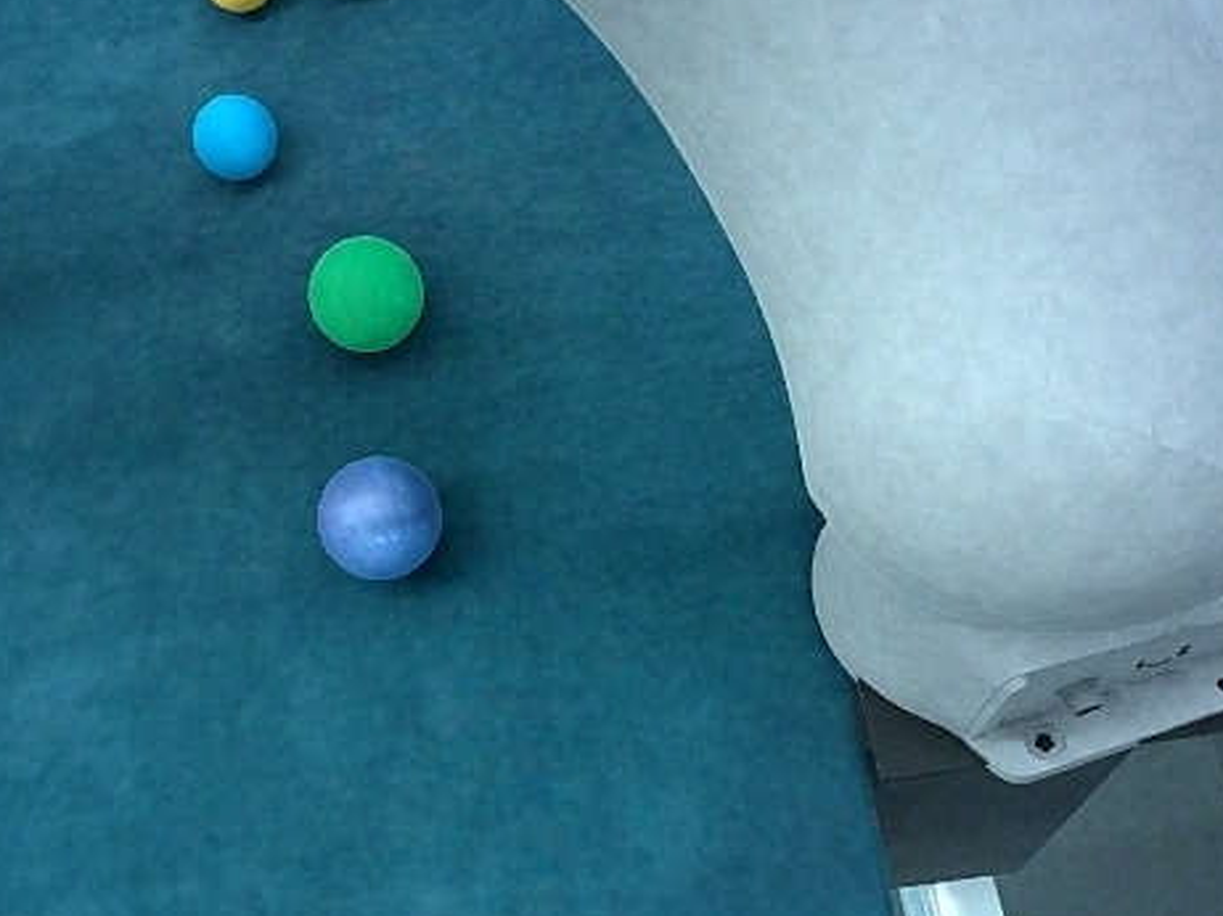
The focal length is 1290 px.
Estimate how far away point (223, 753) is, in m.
0.65
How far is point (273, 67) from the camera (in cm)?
84.2
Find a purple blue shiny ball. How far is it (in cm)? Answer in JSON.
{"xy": [358, 528], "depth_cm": 62.3}
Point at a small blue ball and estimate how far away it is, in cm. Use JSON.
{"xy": [247, 128], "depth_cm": 76.8}
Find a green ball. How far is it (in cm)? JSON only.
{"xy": [348, 305], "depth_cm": 68.3}
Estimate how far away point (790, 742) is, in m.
0.59
